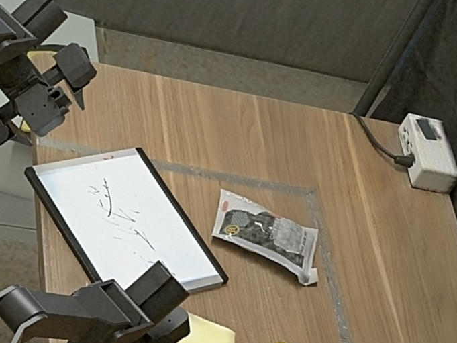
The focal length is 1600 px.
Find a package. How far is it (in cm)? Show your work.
Pixel: (272, 235)
Edges: (216, 216), (313, 258)
Size in pixels = √((313 − 216)² + (258 − 216)²) = 106 px
Actual size ≈ 16.2 cm
Depth = focal length × actual size ÷ size in pixels = 1600 × 16.2 ÷ 106 = 244.5 cm
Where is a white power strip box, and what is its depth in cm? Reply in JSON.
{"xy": [421, 156], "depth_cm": 267.5}
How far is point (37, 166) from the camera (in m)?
2.39
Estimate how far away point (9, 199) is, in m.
3.57
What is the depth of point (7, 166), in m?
3.52
